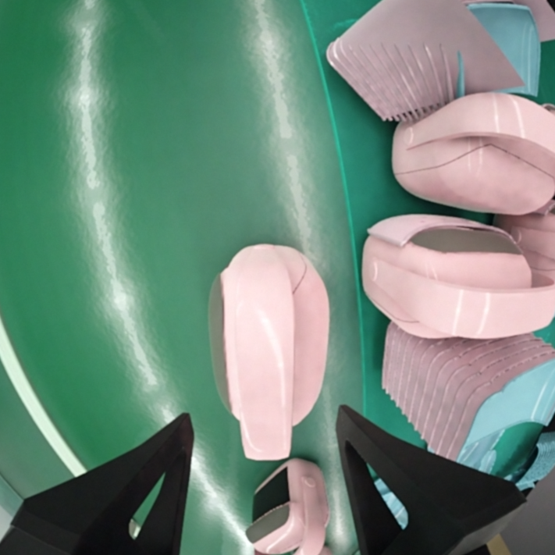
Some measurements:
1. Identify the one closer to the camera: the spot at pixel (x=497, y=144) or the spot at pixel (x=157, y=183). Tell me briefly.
Should be the spot at pixel (x=497, y=144).
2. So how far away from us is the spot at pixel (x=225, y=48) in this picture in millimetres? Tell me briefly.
Around 169 mm.
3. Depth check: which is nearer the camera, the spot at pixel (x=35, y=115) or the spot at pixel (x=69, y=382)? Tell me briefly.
I'd say the spot at pixel (x=35, y=115).
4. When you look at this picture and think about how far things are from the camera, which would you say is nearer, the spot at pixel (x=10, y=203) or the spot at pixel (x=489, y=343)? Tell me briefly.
That's the spot at pixel (x=489, y=343).
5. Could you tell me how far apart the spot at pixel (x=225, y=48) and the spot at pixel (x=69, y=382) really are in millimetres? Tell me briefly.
Just about 362 mm.
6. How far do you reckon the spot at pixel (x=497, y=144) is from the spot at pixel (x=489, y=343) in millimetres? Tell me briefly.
Around 126 mm.
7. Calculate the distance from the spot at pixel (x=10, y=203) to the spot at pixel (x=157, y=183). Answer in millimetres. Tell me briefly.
About 179 mm apart.
